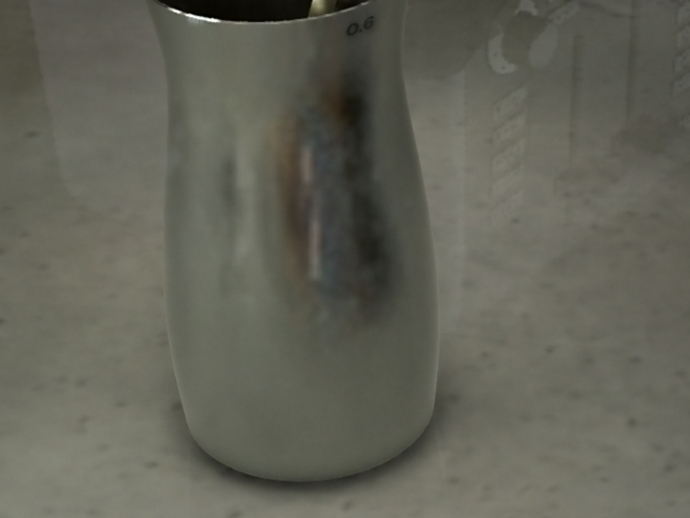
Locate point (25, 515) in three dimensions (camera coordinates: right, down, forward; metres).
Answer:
(-0.098, 0.079, 0.824)

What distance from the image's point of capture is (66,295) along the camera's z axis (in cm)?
93.2

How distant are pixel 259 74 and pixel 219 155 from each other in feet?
0.11

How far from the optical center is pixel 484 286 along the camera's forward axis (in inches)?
36.29

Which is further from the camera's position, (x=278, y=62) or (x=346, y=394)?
(x=346, y=394)

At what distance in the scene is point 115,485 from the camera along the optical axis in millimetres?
835

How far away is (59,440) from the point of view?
0.86 m

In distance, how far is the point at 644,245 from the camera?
93.9 centimetres

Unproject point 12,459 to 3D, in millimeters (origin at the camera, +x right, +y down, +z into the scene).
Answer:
(-105, 64, 850)

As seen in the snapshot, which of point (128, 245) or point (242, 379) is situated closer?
point (242, 379)

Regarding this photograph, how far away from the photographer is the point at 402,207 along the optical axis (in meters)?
0.80

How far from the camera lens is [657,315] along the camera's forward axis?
0.90 m

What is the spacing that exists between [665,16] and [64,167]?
25.7cm

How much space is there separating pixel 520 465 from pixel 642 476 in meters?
0.04

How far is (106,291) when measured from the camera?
0.93 meters

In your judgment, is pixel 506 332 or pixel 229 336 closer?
pixel 229 336

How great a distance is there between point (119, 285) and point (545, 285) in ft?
0.49

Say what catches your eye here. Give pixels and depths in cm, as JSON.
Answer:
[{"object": "cocktail shaker", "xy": [291, 376], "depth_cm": 80.3}]
